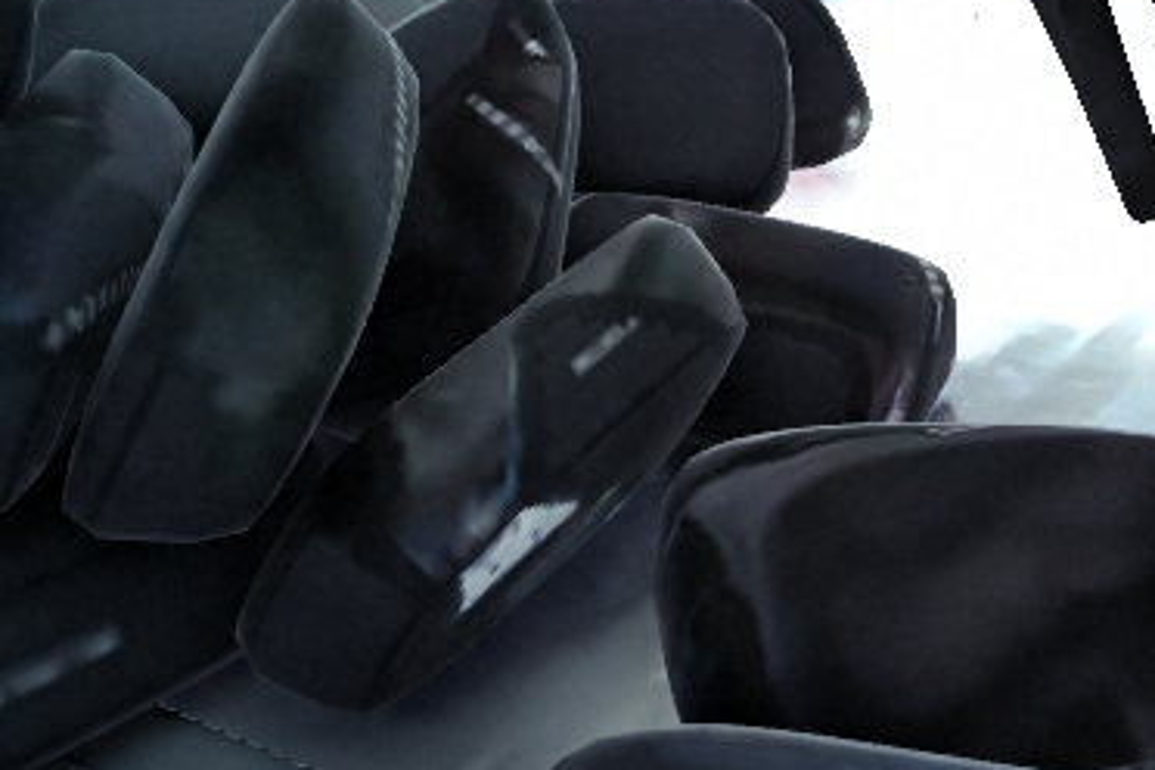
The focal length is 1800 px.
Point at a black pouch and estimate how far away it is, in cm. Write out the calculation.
Position in the image: (560, 426)
Edge pixels: (259, 676), (723, 270)
Size in the image = √((723 − 259)² + (676 − 270)²) = 617 px
Physical size ≈ 12.7 cm
Distance = focal length × physical size / size in the image = 1800 × 12.7 / 617 = 37.1 cm
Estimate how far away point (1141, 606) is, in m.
0.336
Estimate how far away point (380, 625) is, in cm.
31.5
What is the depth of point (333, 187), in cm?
32.1
